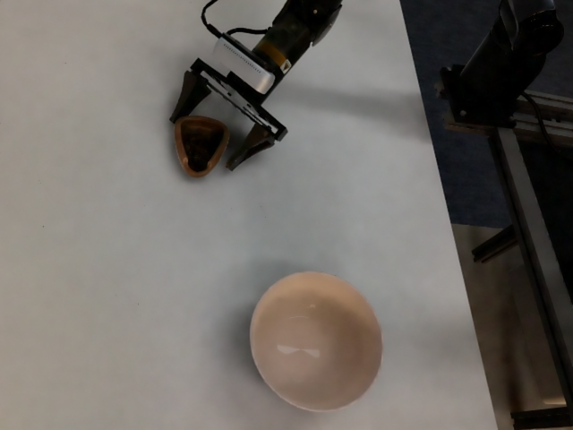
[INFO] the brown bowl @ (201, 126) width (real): 6.8 cm.
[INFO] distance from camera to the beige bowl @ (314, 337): 52.6 cm.
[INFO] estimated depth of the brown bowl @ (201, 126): 62.5 cm.
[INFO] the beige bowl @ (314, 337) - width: 14.8 cm.
